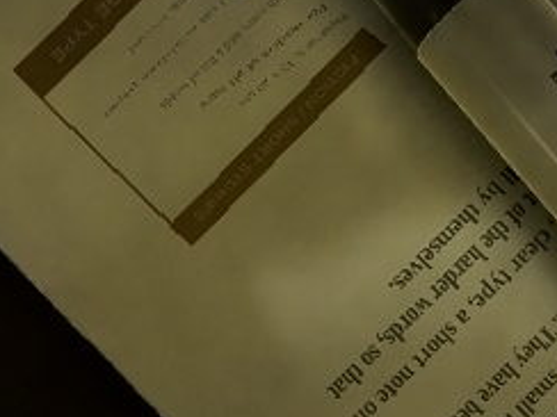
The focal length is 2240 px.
**Question:** How far into the scene is the surface at <441, 103>, counting from the camera in cm? Digits only.
**Answer:** 34.0

**Question:** What's the camera depth reading for the surface at <138, 242> in cm? Digits only.
**Answer:** 34.1

**Question:** please estimate depth for the surface at <213, 215>
Answer in cm. Digits only.
**Answer:** 34.1

